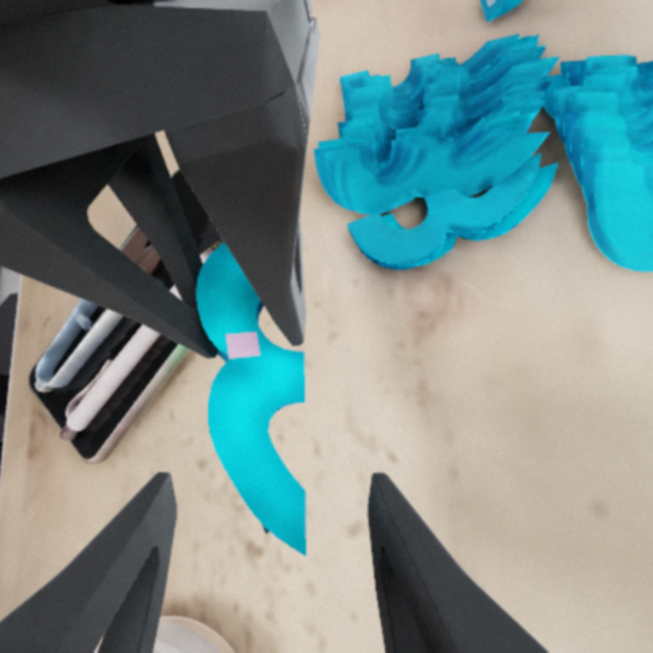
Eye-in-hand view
> Along the tool's pointing axis, how far past the tip is the spot at <478, 223>? Tell me briefly.
0.131 m along the approach axis.
> How far must the fingertips go to be at the spot at <290, 574>? Tell me briefly.
My estimate: 0.119 m.
> How far does the spot at <415, 332> sit to either side of the jaws? Tell me briefly.
Best guess: 0.065 m to the right.
> How far do I need to slide sideways to line up with the spot at <478, 223>? Tell me briefly.
It comes to 0.093 m to the right.
> How far should the end effector advance along its axis to be level with the spot at <415, 332>? Tell me briefly.
Close to 0.110 m.
